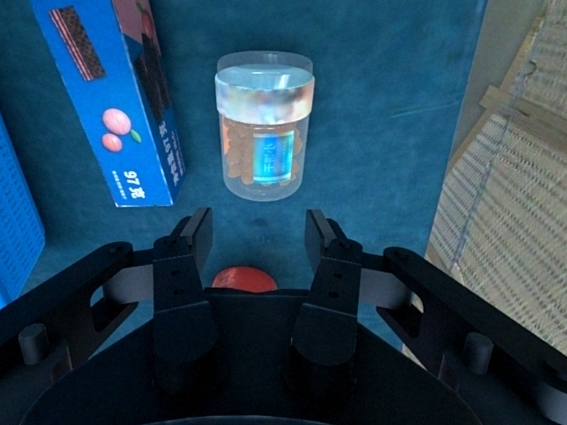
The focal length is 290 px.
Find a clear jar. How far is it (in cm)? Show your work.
Pixel: (261, 164)
Edge pixels: (221, 156), (304, 157)
Size in the image = √((304 − 221)² + (157 − 156)²) = 83 px
Real size ≈ 6.2 cm
Depth = focal length × real size ÷ size in the image = 290 × 6.2 ÷ 83 = 21.7 cm
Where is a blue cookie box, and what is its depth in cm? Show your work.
Pixel: (101, 46)
Edge pixels: (54, 62), (153, 21)
Size in the image = √((153 − 54)² + (62 − 21)²) = 107 px
Real size ≈ 7.1 cm
Depth = focal length × real size ÷ size in the image = 290 × 7.1 ÷ 107 = 19.2 cm
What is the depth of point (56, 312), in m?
0.076
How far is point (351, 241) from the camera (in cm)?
11.0
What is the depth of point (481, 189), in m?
0.884
